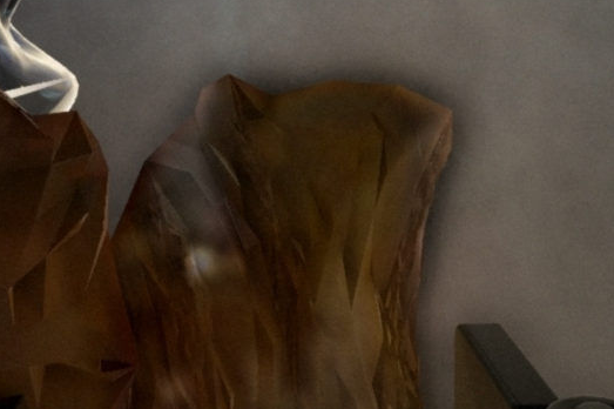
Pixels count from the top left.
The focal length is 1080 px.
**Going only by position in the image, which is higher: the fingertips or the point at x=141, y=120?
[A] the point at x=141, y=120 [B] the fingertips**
A

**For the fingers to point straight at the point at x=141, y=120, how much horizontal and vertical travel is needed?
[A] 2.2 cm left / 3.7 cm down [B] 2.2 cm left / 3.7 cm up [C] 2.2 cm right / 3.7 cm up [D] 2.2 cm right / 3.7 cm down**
B

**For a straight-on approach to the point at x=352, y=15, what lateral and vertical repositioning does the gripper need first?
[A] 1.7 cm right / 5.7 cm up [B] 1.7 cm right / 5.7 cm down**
A

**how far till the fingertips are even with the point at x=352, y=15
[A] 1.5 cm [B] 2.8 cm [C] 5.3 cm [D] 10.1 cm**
B

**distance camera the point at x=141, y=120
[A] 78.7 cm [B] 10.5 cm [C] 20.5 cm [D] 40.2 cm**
C

